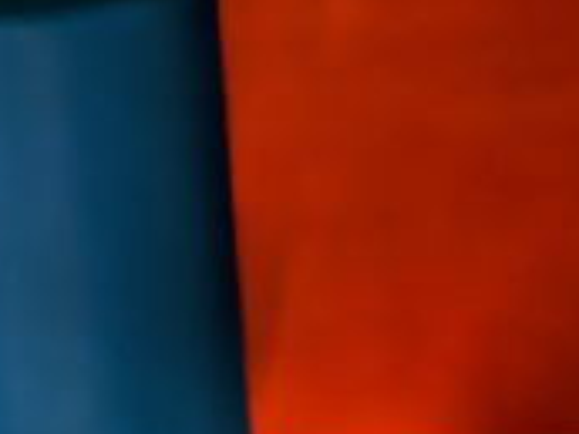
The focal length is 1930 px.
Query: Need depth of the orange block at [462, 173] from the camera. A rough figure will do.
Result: 14 cm
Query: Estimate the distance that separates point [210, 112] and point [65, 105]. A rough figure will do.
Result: 1 cm
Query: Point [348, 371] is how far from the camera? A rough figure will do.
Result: 14 cm
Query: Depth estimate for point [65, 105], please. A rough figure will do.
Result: 13 cm
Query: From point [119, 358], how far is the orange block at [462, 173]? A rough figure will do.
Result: 3 cm
